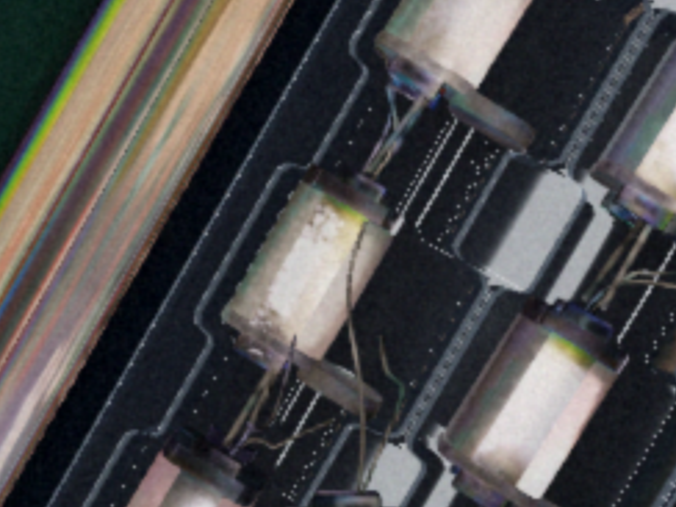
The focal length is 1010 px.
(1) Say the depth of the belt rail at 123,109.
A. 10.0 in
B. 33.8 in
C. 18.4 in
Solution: A
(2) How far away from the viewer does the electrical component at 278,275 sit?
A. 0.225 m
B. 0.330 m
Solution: A
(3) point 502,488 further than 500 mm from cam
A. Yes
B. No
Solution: B
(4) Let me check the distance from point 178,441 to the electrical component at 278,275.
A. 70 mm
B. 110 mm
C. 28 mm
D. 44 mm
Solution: D
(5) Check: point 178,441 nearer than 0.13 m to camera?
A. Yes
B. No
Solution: B
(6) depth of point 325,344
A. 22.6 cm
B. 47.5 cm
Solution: A
